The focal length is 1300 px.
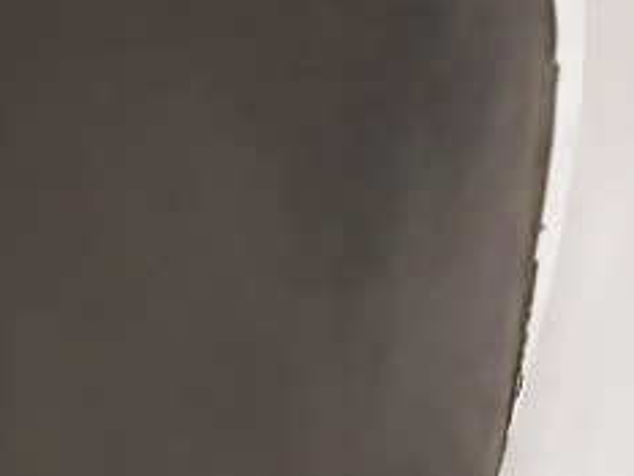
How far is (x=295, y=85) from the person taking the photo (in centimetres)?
14.0

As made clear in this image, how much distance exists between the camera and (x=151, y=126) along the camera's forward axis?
0.143 m

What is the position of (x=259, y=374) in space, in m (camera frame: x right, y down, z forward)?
(-0.006, 0.015, 0.149)

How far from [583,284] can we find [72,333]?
0.202 ft

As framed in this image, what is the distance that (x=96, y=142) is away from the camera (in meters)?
0.144

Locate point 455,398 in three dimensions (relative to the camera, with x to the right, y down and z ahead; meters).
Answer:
(0.017, 0.019, 0.157)

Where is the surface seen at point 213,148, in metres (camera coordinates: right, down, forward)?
(-0.011, -0.010, 0.142)

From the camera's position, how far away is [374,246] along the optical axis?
0.146 meters

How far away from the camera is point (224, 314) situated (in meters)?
0.148

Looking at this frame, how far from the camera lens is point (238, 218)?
0.144m

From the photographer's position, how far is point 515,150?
0.154 m

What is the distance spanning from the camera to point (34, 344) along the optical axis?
150mm

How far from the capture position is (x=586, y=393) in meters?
0.166
